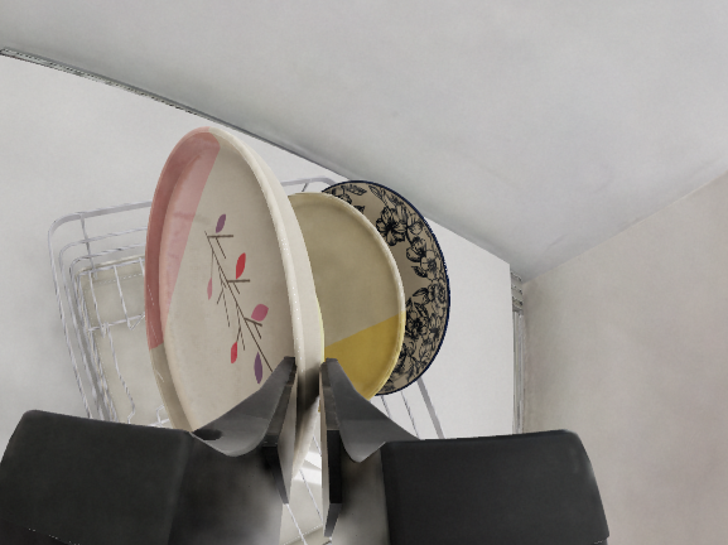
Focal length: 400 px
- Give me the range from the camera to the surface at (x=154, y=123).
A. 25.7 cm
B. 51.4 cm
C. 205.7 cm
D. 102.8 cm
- B. 51.4 cm
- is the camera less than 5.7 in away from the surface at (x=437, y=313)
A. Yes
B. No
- B. No
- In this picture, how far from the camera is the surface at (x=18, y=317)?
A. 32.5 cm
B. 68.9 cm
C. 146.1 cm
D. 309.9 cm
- A. 32.5 cm
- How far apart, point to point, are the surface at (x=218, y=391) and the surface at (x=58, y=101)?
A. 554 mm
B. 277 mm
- A. 554 mm
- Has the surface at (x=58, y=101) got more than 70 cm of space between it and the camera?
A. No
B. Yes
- A. No
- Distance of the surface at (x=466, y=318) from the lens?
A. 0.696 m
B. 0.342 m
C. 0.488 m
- A. 0.696 m
